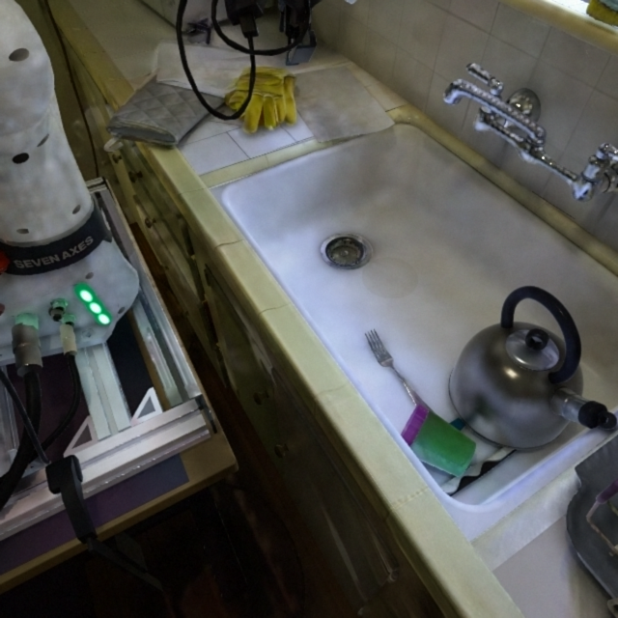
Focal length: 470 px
How far does the camera sit from pixel (267, 493)? Use cm. Roughly is fine. Digits only. -> 142
Need to know if the steel kettle at pixel (535, 421) is further from the camera than the paper towel at pixel (332, 99). -> No.
From where this photo was taken, how far away is pixel (40, 543)? Use cm. Roughly is fine. Digits only. -> 49
Which of these is closer to the viewer: pixel (71, 111) or the grey oven mitt at pixel (152, 99)? -> grey oven mitt at pixel (152, 99)
how far away is the steel kettle at pixel (535, 421) from the paper towel at pixel (332, 99)
Use cm. Roughly is fine. Digits only. -> 78
